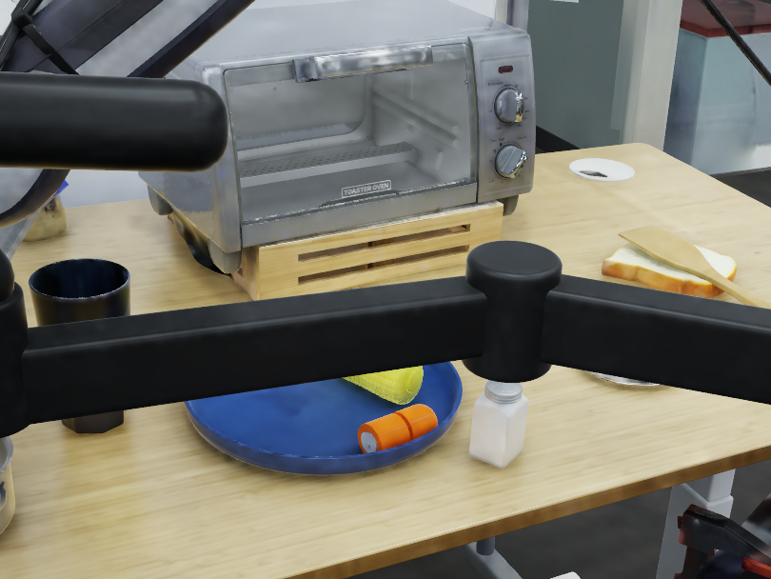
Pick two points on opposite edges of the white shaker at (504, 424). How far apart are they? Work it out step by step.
Real size ≈ 4.6 cm
Edge pixels: (472, 420), (525, 427)
Size in pixels = √((525 − 472)² + (427 − 420)²) = 53 px
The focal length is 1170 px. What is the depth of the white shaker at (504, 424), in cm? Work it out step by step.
Distance = focal length × real size ÷ size in pixels = 1170 × 4.6 ÷ 53 = 101.5 cm
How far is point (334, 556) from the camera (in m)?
0.859
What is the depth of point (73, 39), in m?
0.564
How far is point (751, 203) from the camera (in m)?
1.583
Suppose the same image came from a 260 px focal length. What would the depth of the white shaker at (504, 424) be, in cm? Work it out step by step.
Distance = focal length × real size ÷ size in pixels = 260 × 4.6 ÷ 53 = 22.6 cm
